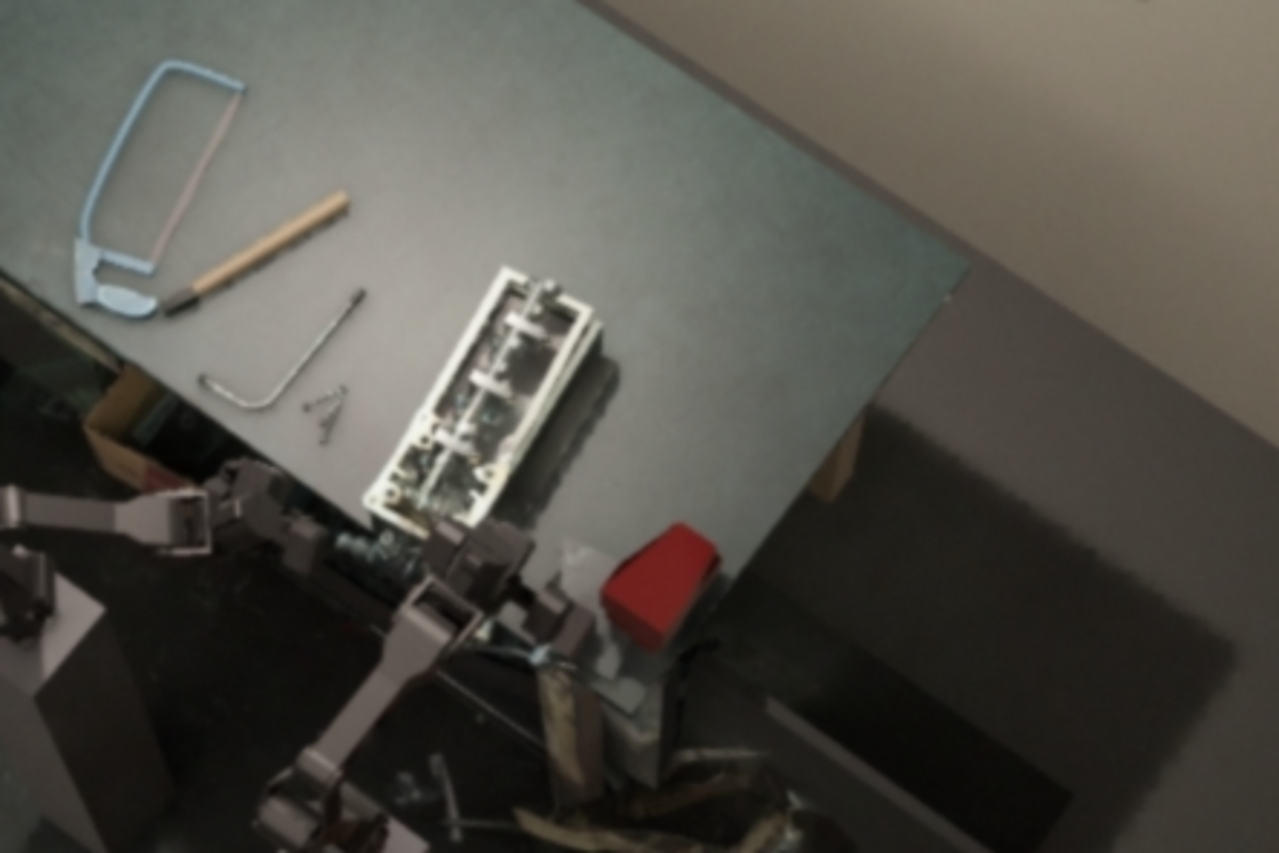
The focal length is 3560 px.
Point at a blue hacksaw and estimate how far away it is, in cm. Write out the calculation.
Location: (90, 295)
Edge pixels: (98, 170), (187, 205)
Span in the image = sqrt((187 - 98)**2 + (205 - 170)**2) = 96 px
Real span ~ 12.3 cm
Distance = focal length * real span / span in the image = 3560 * 12.3 / 96 = 456.1 cm
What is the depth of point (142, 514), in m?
4.084
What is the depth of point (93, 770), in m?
4.739
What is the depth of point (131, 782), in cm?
493.0
